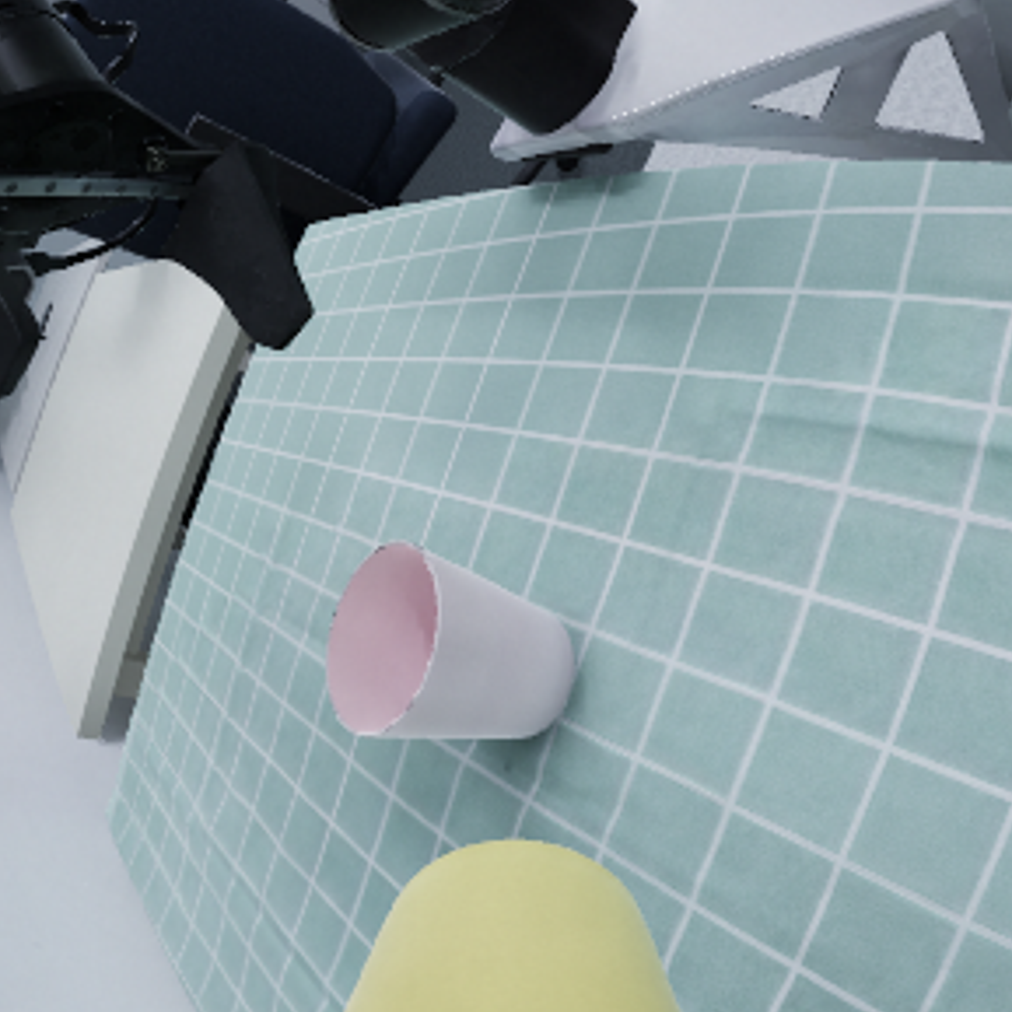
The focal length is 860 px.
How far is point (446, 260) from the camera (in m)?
0.519
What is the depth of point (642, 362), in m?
0.372
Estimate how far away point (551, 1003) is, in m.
0.120
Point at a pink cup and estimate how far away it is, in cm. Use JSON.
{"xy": [414, 653], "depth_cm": 37.4}
